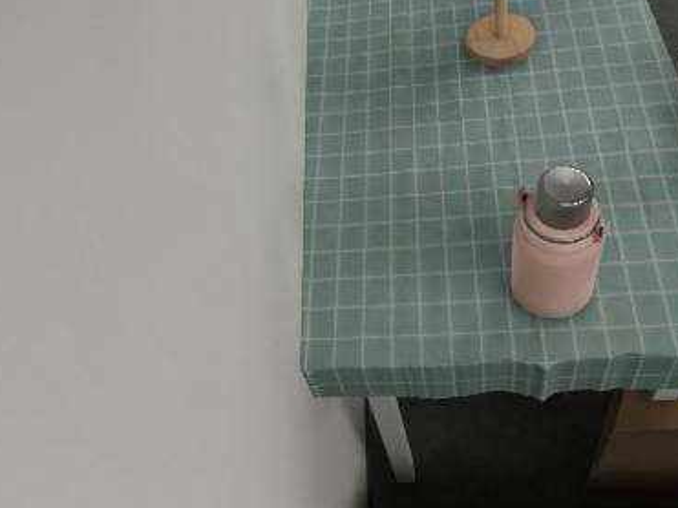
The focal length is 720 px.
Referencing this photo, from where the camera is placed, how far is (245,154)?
0.791m

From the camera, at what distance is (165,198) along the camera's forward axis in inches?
21.29

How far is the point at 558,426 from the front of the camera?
5.314 ft

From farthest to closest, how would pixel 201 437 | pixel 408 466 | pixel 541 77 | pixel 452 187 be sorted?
1. pixel 408 466
2. pixel 541 77
3. pixel 452 187
4. pixel 201 437

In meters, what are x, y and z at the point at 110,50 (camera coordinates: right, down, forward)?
(-0.151, -0.135, 0.467)

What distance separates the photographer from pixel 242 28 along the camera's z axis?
83.4 centimetres

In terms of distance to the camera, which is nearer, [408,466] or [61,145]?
[61,145]

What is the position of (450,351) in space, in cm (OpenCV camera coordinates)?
(14.6, 12.8, 94.8)

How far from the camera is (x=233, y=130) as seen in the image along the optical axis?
747 mm

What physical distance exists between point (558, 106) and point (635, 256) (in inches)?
11.67

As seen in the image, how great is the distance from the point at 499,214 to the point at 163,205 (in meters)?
0.633

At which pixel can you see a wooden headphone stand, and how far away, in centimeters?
(505, 31), 121.6 centimeters

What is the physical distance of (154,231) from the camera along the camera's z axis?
0.515m

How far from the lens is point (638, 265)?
3.183 feet

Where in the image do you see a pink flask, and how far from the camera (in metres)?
[563, 284], 0.873 metres

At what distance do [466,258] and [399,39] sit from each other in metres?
0.487

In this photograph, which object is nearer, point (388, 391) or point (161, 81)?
point (161, 81)

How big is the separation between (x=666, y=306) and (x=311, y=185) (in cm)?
54.0

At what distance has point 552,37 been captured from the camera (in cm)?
123.4
